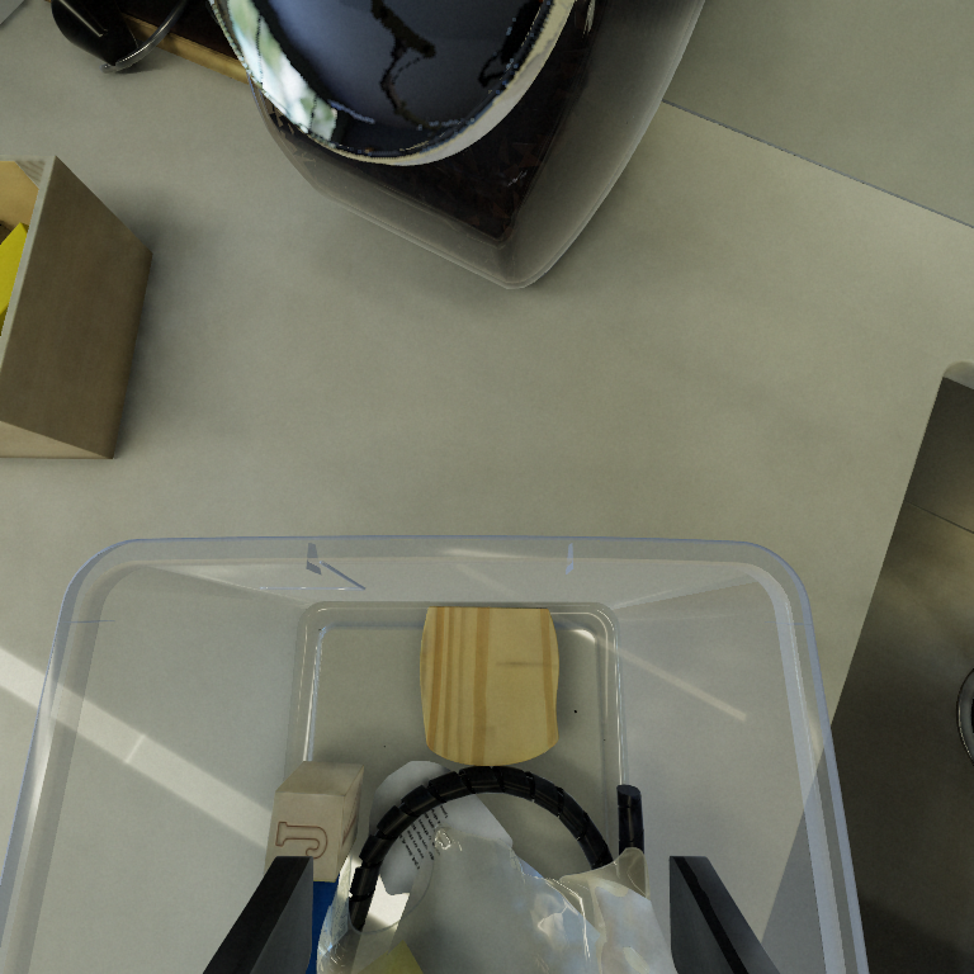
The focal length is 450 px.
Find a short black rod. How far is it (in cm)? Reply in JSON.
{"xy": [628, 827], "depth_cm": 19.0}
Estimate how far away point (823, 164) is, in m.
0.291
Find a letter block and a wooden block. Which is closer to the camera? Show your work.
Letter block: pixel (329, 822), depth ≈ 17.7 cm
Wooden block: pixel (488, 653), depth ≈ 21.2 cm
Compare the depths: 17.7 < 21.2
Closer: letter block
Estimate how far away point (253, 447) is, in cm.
24.7
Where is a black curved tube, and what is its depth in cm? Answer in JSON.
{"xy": [392, 830], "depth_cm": 19.3}
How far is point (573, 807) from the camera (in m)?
0.197
